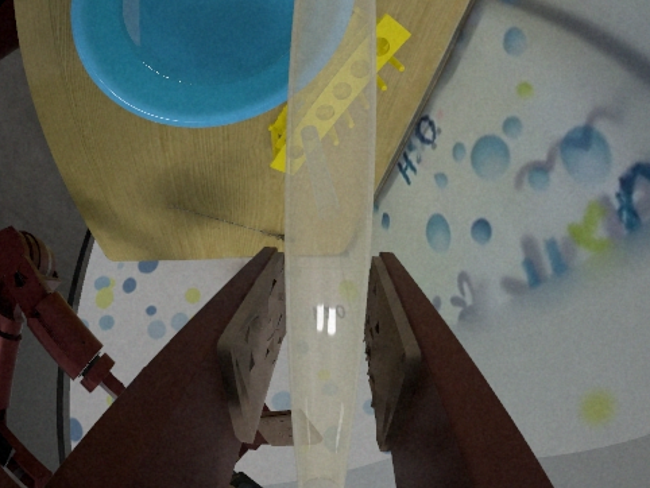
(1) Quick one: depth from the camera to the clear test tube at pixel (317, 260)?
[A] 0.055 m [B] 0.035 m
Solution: [A] 0.055 m
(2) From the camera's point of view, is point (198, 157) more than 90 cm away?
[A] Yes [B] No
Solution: [B] No
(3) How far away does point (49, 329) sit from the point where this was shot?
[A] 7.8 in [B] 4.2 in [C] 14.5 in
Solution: [A] 7.8 in
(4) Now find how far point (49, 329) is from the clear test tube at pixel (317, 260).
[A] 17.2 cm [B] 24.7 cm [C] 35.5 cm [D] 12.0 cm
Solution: [C] 35.5 cm
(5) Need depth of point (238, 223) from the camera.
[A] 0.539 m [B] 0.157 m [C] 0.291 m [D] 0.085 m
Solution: [A] 0.539 m
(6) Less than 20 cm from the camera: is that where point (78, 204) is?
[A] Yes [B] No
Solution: [B] No
